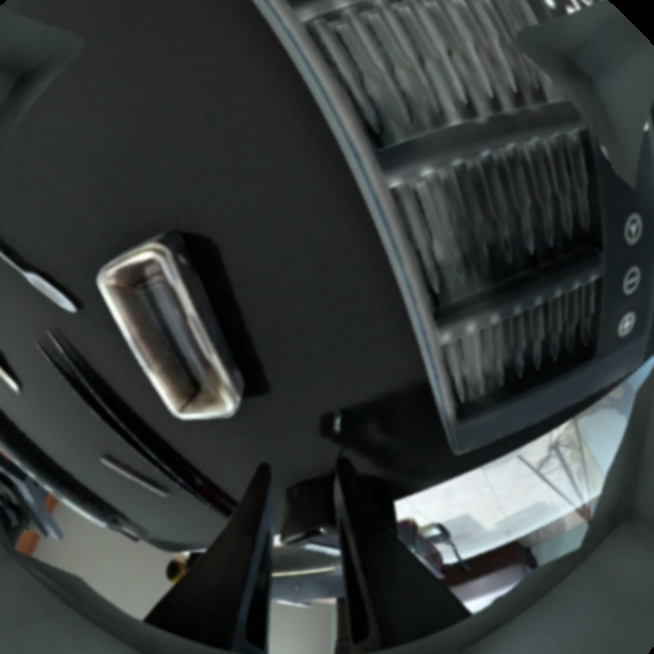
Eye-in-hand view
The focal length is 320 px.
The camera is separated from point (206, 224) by 8.4 cm.
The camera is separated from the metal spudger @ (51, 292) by 8.8 cm.
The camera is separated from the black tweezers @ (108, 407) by 11.3 cm.
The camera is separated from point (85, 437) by 13.6 cm.
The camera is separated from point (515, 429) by 9.4 cm.
